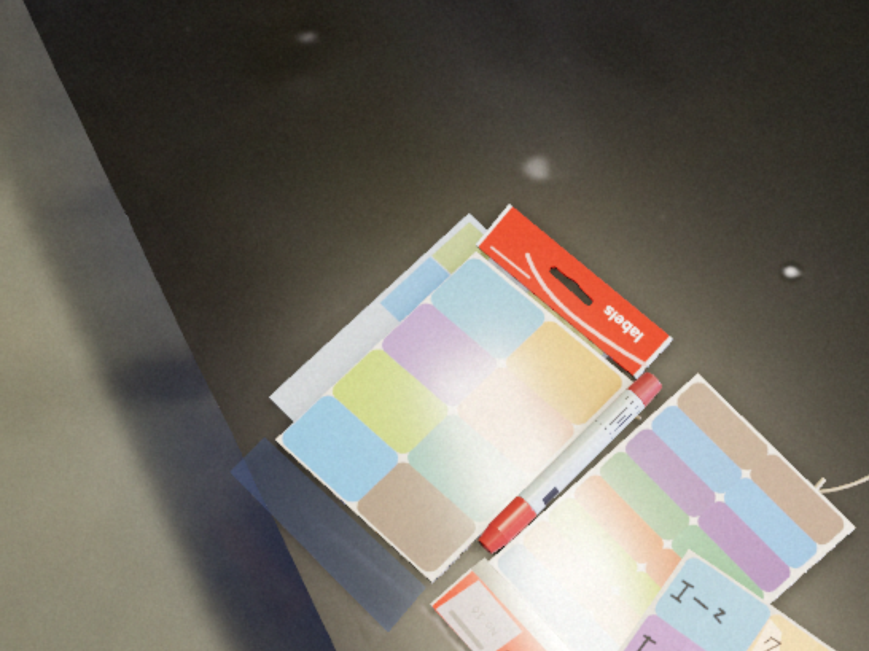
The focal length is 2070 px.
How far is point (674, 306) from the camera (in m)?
1.297
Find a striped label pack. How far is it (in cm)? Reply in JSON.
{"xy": [643, 491], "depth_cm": 125.3}
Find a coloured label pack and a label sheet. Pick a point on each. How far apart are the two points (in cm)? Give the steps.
Coloured label pack: pixel (508, 411), depth ≈ 127.1 cm
Label sheet: pixel (374, 327), depth ≈ 129.8 cm
Offset in the image plane ≈ 9.9 cm
Depth offset = 129.8 − 127.1 = 2.7 cm
Distance = √(offset in the image plane² + depth offset²) = √(9.9² + 2.7²) = 10.3 cm
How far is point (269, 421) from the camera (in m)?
1.282
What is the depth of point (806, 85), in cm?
134.5
